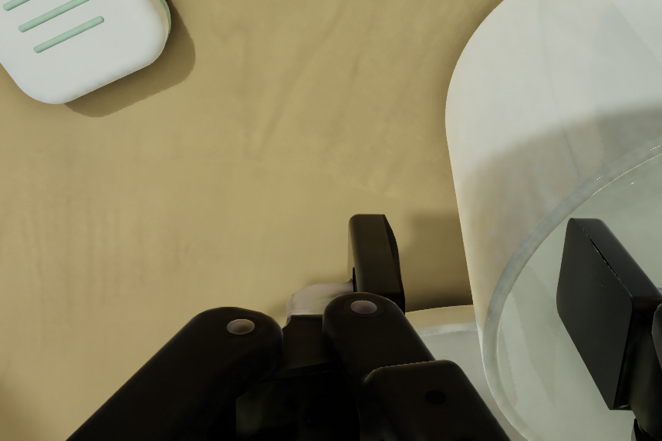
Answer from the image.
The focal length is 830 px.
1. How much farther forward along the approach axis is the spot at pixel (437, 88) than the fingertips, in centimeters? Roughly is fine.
Around 7cm
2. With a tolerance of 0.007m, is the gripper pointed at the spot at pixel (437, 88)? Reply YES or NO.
NO
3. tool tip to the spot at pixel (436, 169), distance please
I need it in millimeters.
Around 78mm
